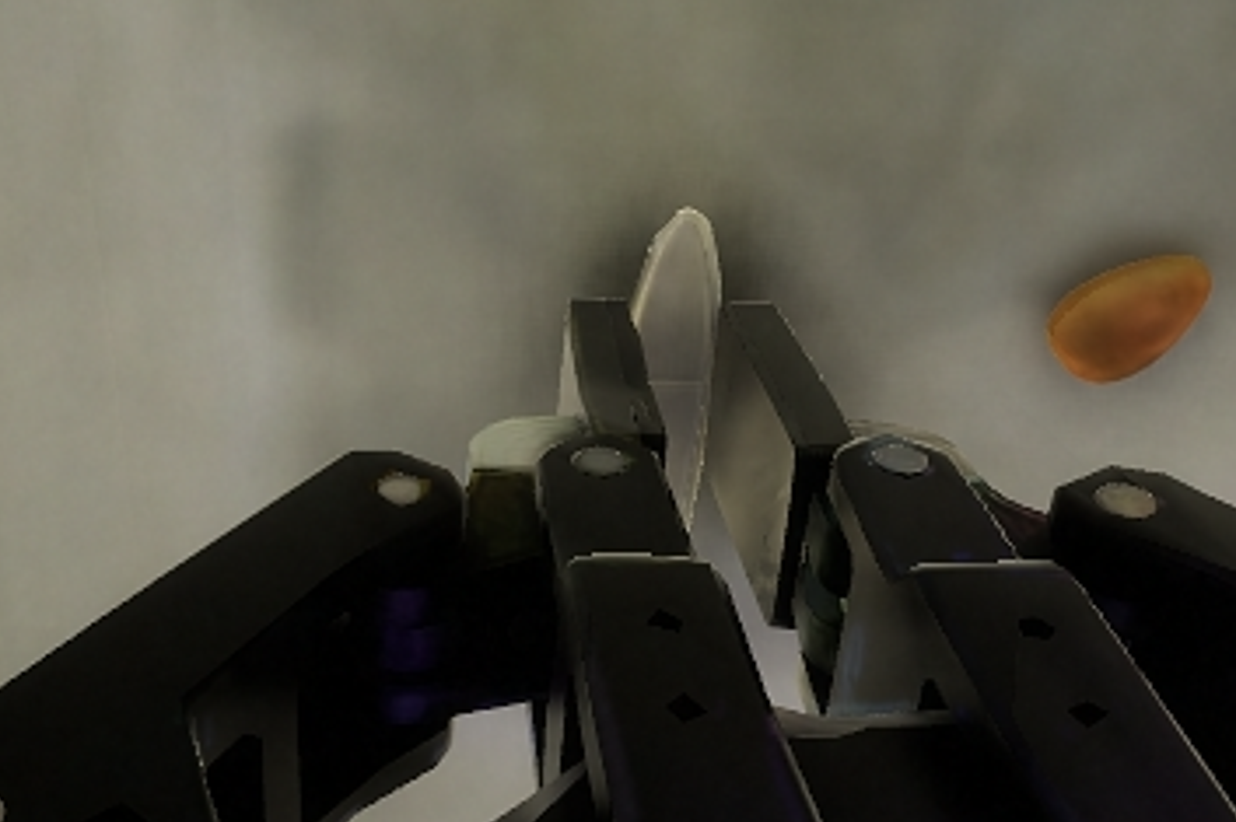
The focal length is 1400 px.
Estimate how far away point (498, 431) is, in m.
0.141
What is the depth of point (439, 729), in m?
0.125
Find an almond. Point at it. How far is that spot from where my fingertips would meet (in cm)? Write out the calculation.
Where the fingertips would meet: at (663, 376), depth ≈ 17.2 cm
Almond: at (1104, 351), depth ≈ 17.0 cm
Ahead = object depth − fingertip depth = 17.0 − 17.2 = -0.2 cm
Right of the fingertips ≈ 5.3 cm
Down from the fingertips ≈ -0.3 cm
Total distance = √(ahead² + right² + down²) = √((-0.2)² + 5.3² + (-0.3)²) = 5.3 cm
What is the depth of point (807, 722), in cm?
9.8
